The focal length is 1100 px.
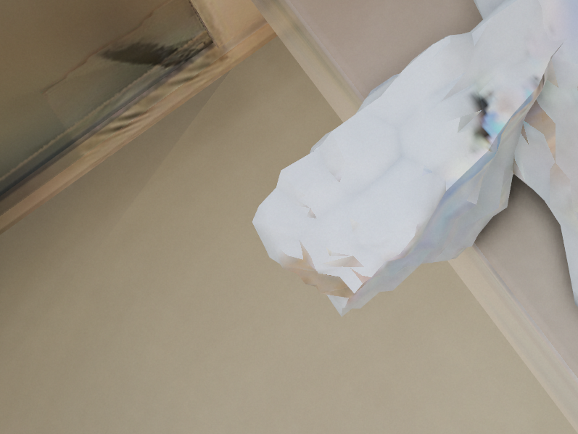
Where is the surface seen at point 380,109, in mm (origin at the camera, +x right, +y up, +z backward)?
(17, 20, -202)

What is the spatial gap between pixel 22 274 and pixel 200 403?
9.3cm

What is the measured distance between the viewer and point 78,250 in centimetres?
46.0

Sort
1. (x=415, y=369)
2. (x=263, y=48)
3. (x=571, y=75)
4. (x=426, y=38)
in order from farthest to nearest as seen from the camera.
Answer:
(x=263, y=48) → (x=415, y=369) → (x=426, y=38) → (x=571, y=75)

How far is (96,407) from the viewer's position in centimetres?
44.9

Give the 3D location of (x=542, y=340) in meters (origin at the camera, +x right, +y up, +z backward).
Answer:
(0.053, -0.026, -0.232)

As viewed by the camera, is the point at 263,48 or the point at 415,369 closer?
the point at 415,369

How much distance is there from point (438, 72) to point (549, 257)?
0.185ft

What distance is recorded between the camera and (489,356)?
1.431 feet

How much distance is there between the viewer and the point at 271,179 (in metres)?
0.46

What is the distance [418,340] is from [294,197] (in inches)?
9.50

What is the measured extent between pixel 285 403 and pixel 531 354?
193mm

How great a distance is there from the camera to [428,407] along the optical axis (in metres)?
0.43

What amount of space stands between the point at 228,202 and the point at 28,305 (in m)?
0.09

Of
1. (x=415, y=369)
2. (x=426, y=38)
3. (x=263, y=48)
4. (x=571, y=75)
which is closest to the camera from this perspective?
(x=571, y=75)

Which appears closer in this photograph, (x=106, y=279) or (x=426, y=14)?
(x=426, y=14)

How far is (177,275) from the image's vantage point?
0.45 metres

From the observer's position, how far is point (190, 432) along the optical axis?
1.454 feet

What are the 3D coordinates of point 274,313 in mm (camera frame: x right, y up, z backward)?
(-6, -39, -448)

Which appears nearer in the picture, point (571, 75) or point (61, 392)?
point (571, 75)

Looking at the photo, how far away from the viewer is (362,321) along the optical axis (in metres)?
0.44

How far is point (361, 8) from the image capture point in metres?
0.24
